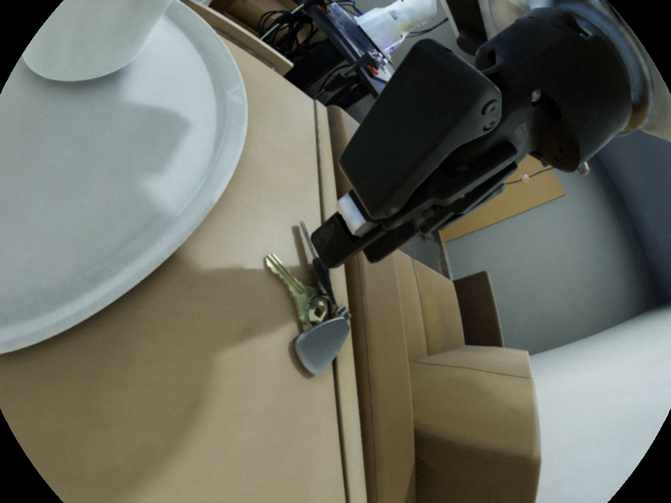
How much farther off is the keys located at (x=314, y=346) than the spot at pixel (x=139, y=356)? No need to be exact.
6 cm.
Give me the depth of the spot at pixel (x=150, y=427). No need to be exact.
6 cm.
Camera distance of the spot at pixel (x=198, y=219)? No need to be exact.
9 cm.
